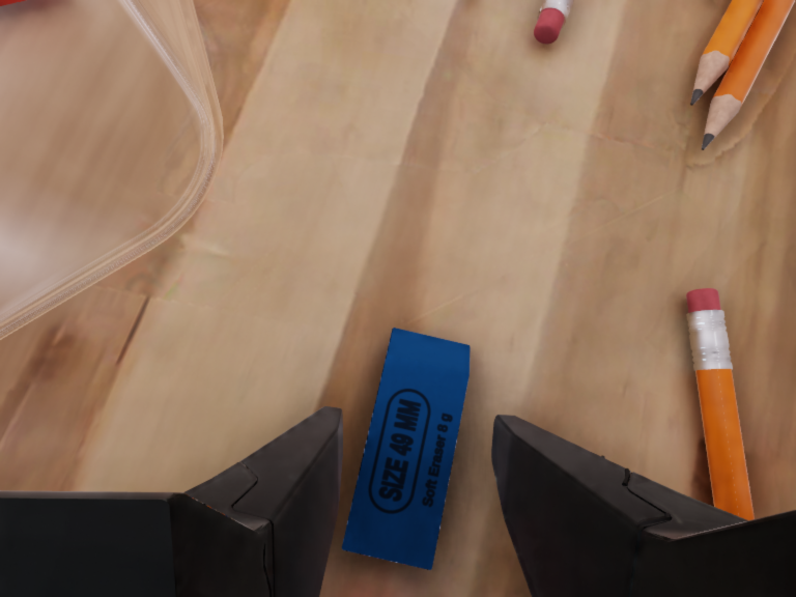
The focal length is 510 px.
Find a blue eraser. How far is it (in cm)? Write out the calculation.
Location: (410, 413)
Opposite edges: (386, 559), (436, 337)
Apparent span = √((436 − 386)² + (559 − 337)²) = 228 px
Actual span ≈ 4.9 cm
Depth = focal length × actual span / apparent span = 510 × 4.9 / 228 = 11.0 cm
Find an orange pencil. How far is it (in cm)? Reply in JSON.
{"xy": [709, 336], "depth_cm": 12.0}
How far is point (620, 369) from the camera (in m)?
0.124
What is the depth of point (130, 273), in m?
0.123
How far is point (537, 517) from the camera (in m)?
0.083
